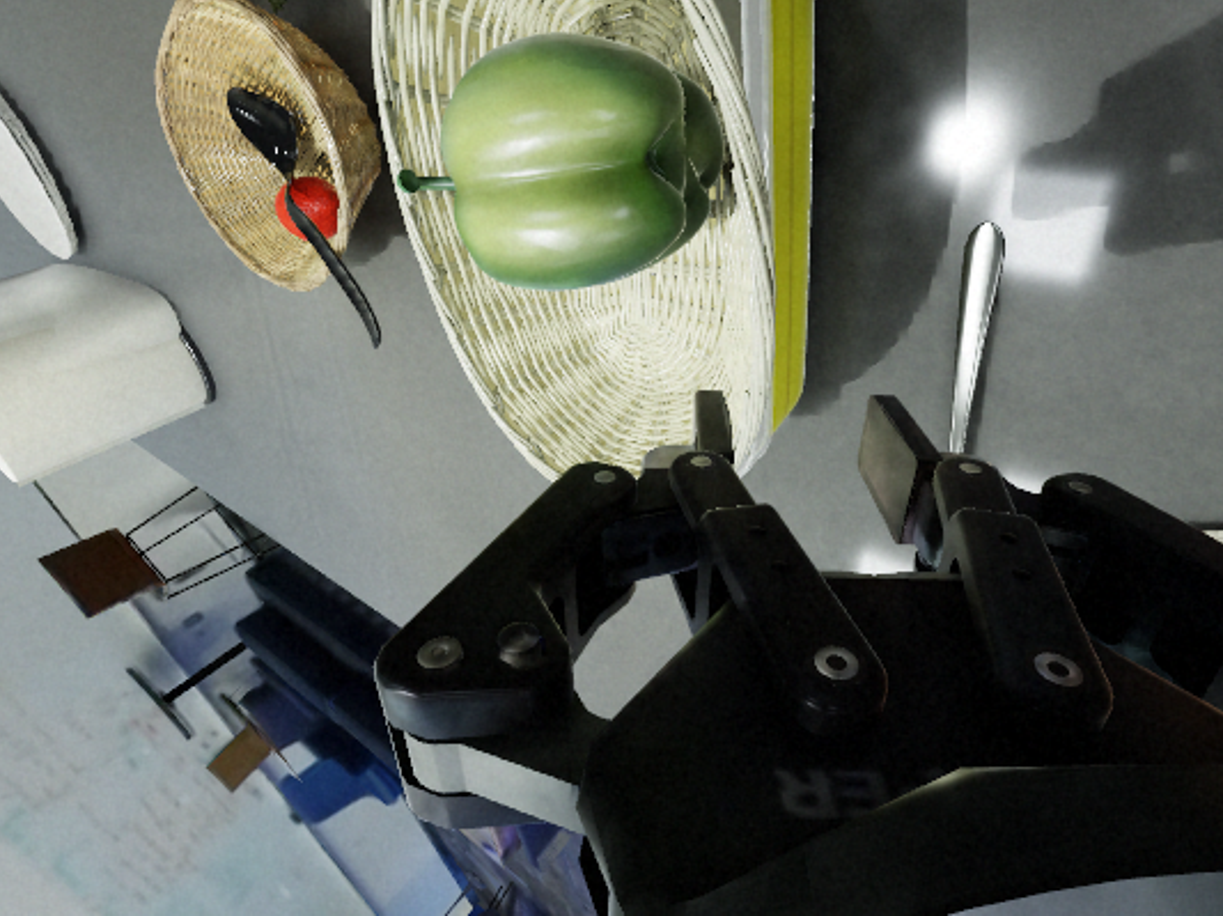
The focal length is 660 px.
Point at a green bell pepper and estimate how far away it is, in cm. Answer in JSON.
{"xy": [544, 129], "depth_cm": 18.9}
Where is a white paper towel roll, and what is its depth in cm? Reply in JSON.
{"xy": [125, 352], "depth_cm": 77.4}
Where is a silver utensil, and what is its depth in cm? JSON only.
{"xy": [971, 347], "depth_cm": 27.4}
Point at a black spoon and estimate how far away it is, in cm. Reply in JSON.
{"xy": [271, 134], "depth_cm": 47.0}
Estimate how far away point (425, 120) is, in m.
0.26
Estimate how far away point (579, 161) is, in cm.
19.4
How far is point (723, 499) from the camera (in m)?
0.11
